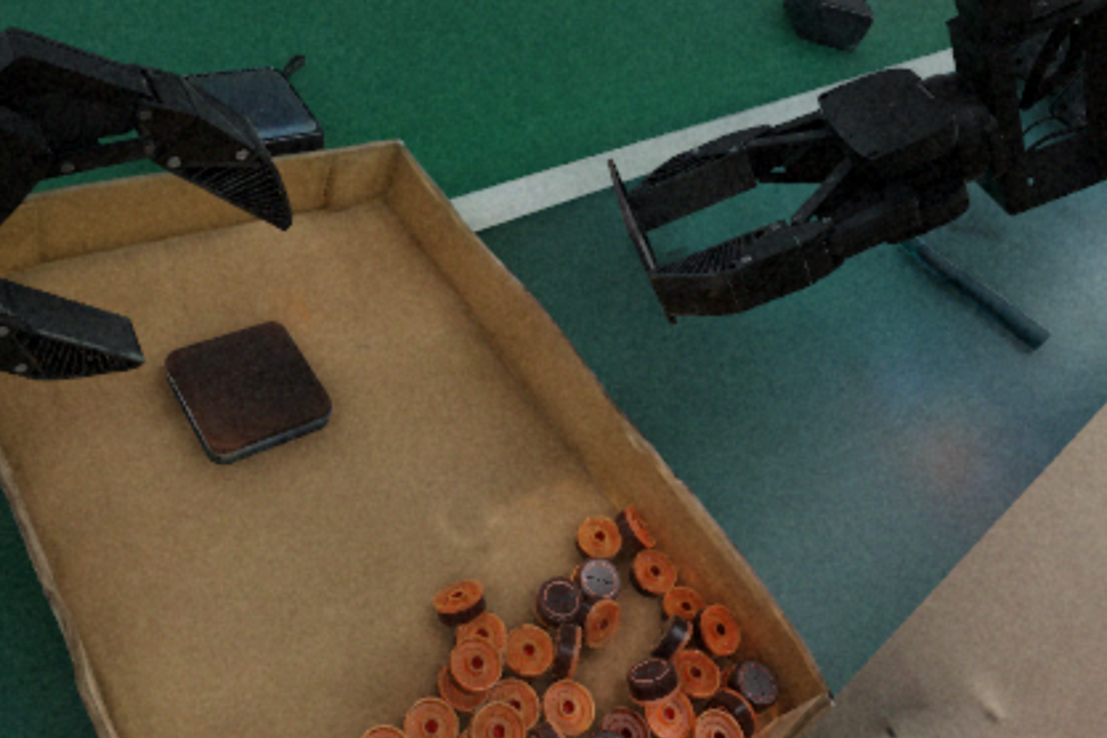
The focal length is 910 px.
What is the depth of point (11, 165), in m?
0.274
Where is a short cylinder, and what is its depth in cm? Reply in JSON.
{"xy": [588, 577], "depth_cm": 50.7}
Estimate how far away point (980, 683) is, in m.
1.446
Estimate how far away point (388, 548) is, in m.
0.498
